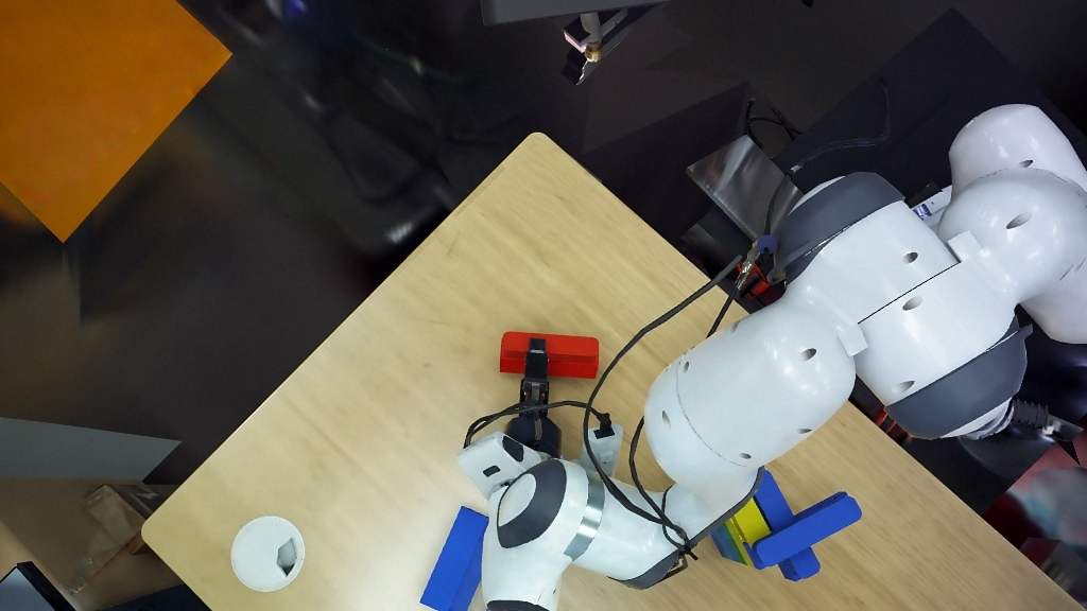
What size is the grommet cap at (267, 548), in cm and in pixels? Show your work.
Actual size ~ 8.9 cm
Edges: (267, 517), (267, 589)
Apparent size = 589 - 517 = 72 px
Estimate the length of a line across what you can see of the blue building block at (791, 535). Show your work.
Actual size ~ 13.0 cm
Edges: (750, 558), (856, 501)
Apparent size = sqrt((856 - 750)**2 + (558 - 501)**2) = 120 px
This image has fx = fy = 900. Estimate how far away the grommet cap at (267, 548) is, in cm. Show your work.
Depth = focal length * actual size / apparent size = 900 * 8.9 / 72 = 111.2 cm
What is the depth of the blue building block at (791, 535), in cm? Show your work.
Depth = focal length * actual size / apparent size = 900 * 13.0 / 120 = 97.5 cm
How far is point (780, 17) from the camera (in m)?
2.175
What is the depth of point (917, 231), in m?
0.669
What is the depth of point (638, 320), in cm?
122.2
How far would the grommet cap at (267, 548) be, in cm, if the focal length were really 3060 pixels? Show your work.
Depth = focal length * actual size / apparent size = 3060 * 8.9 / 72 = 378.2 cm
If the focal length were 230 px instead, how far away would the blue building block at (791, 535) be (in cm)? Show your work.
Depth = focal length * actual size / apparent size = 230 * 13.0 / 120 = 24.9 cm
